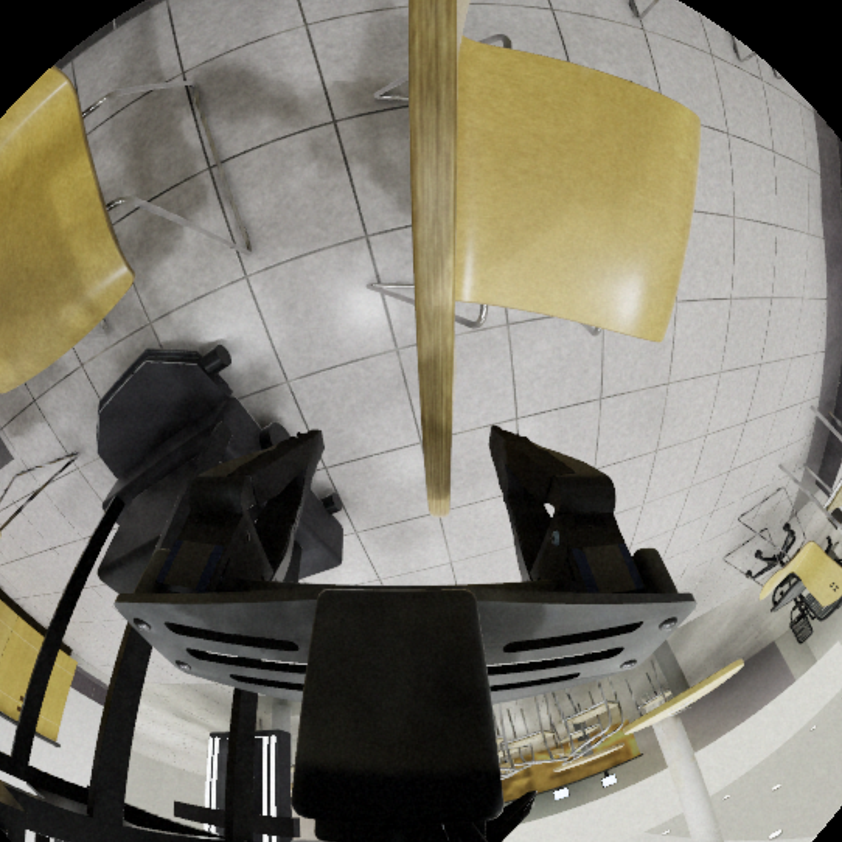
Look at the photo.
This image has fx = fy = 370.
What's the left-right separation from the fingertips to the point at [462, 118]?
right 6 centimetres

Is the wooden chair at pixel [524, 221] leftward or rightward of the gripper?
right

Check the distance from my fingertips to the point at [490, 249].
about 37 centimetres

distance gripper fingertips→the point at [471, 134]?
about 42 centimetres

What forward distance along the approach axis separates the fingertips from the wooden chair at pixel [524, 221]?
about 36 centimetres

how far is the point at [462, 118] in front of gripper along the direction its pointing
about 34 centimetres

